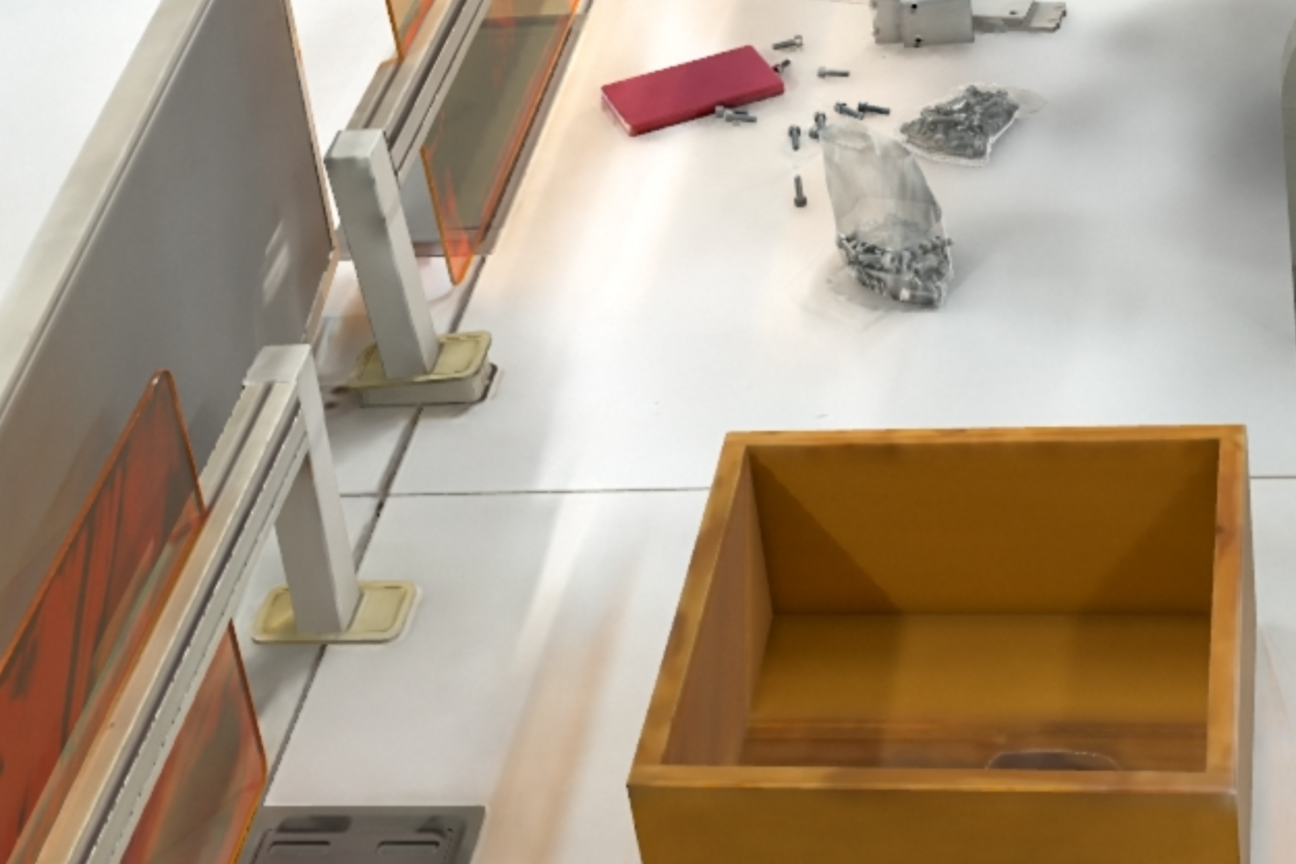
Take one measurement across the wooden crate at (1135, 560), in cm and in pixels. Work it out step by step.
Actual size ≈ 30.4 cm
Edge pixels: (651, 698), (1254, 713)
Apparent size = √((1254 − 651)² + (713 − 698)²) = 603 px
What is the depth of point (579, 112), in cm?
225.5
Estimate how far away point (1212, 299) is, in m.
1.90
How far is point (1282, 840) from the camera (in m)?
1.45
